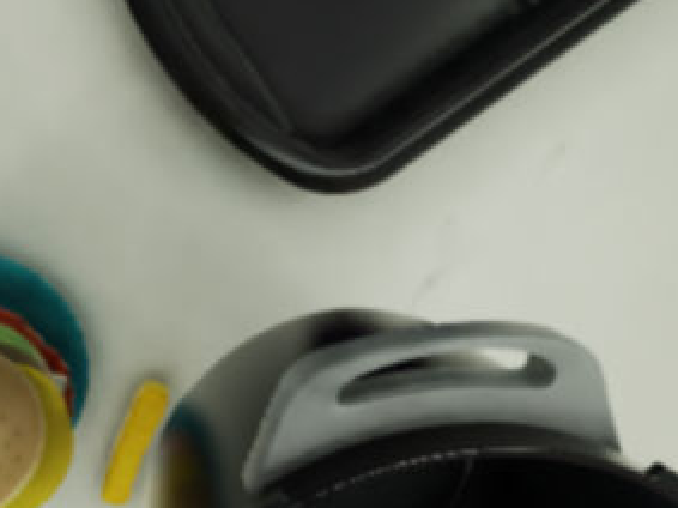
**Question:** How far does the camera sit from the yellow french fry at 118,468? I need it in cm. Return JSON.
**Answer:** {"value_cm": 25.9}

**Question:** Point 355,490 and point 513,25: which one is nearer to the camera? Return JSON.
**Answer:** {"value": "point 355,490"}

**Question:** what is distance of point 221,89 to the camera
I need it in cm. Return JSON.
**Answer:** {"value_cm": 22.7}

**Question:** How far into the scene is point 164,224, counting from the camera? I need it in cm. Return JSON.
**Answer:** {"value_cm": 26.0}

